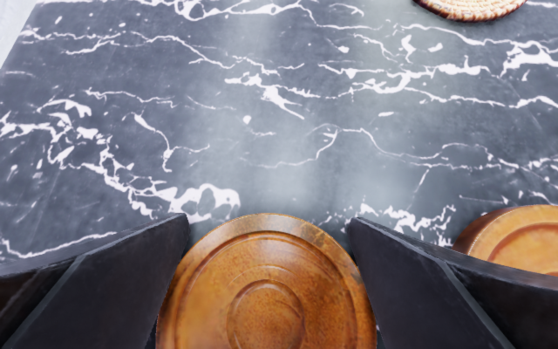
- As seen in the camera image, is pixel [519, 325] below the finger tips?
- Yes
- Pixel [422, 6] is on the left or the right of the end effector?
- Right
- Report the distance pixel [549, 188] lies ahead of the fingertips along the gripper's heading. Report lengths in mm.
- Around 19 mm
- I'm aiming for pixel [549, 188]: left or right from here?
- Right
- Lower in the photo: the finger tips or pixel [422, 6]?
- The finger tips
